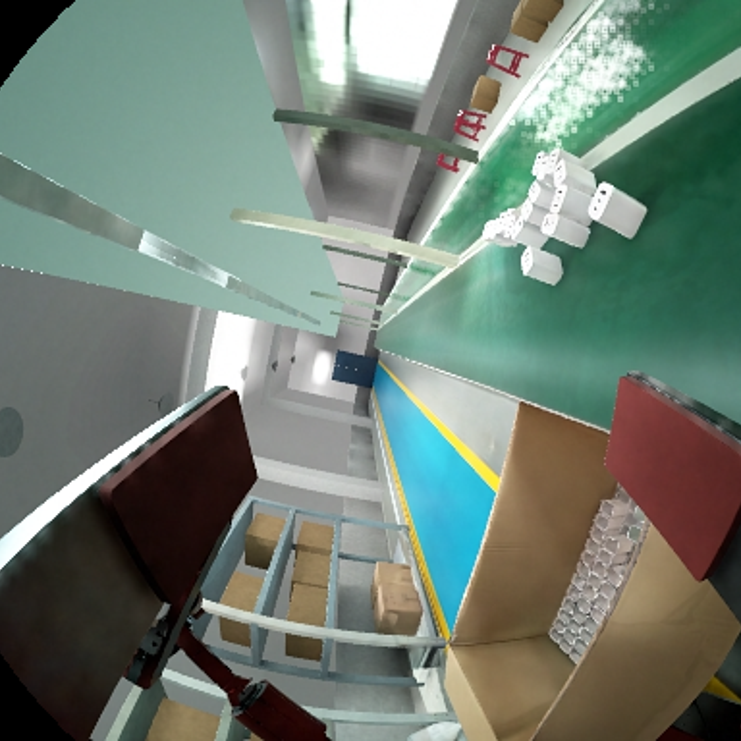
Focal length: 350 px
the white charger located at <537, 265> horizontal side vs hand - Right.
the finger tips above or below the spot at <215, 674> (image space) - Above.
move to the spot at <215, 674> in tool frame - Left by 23.2 cm, down by 35.8 cm and forward by 6.4 cm.
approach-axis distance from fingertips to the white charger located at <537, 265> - 40.7 cm.
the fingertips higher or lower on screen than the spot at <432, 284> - Lower.
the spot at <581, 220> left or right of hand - Right.
